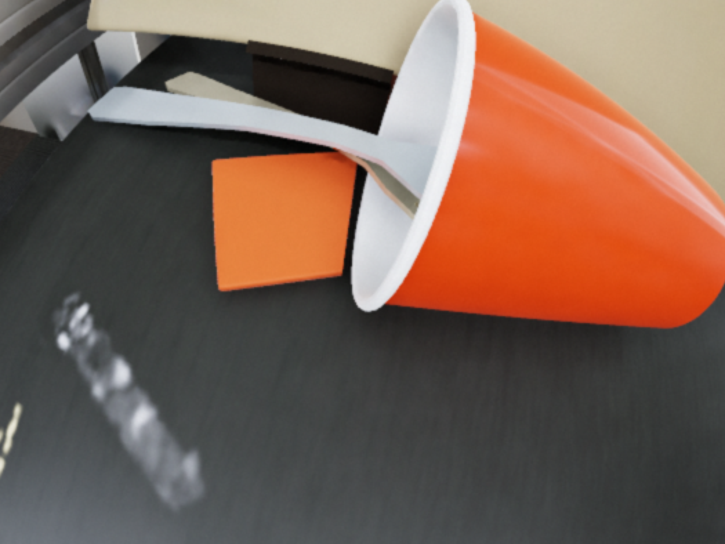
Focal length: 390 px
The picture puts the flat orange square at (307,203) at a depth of 0.12 m.
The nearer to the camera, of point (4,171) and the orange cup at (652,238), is the orange cup at (652,238).
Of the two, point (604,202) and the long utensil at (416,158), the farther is the long utensil at (416,158).
